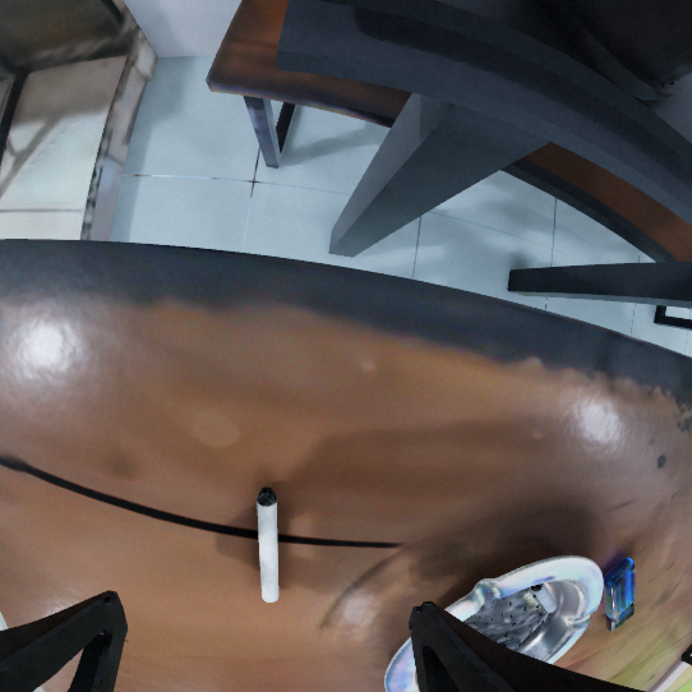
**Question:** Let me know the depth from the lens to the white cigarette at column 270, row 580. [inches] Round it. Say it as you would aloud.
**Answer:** Five inches.

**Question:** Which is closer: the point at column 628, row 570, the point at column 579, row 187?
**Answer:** The point at column 628, row 570.

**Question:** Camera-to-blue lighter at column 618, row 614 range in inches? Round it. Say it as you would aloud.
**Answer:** Six inches.

